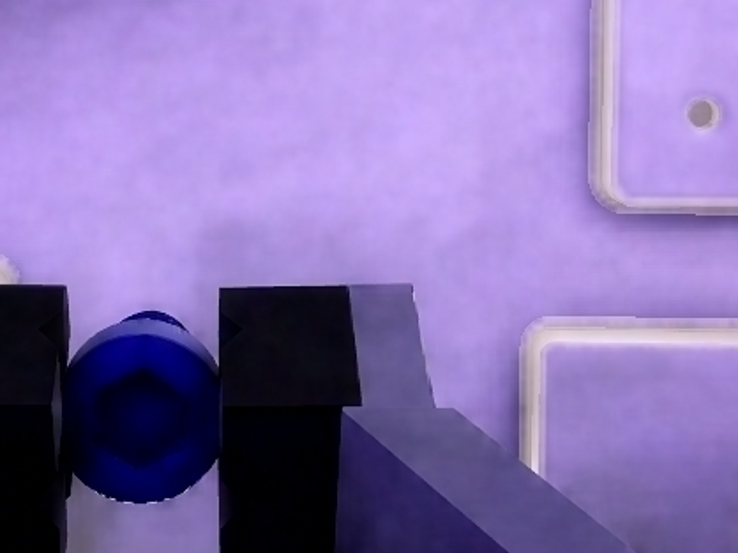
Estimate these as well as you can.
(1) distance from camera to the spot at pixel (722, 48)?
[1] 47.6 cm [2] 32.0 cm [3] 21.5 cm [4] 70.9 cm
Solution: [3]
(2) Compute the depth of the spot at pixel (564, 343) in camera coordinates.
[1] 22.0 cm [2] 33.7 cm
Solution: [1]
(3) the depth at the spot at pixel (239, 311)?
[1] 13.6 cm [2] 26.4 cm [3] 7.0 cm
Solution: [1]
(4) Camera-wise, the spot at pixel (673, 552) or the spot at pixel (50, 313), which is closer?
[1] the spot at pixel (50, 313) [2] the spot at pixel (673, 552)
Solution: [1]
(5) Does the spot at pixel (366, 20) sit beyond the 47 cm mark from the camera?
[1] No [2] Yes
Solution: [1]
(6) From where this photo was taken, how far away is the spot at pixel (394, 348)?
[1] 13.3 cm [2] 28.4 cm
Solution: [1]
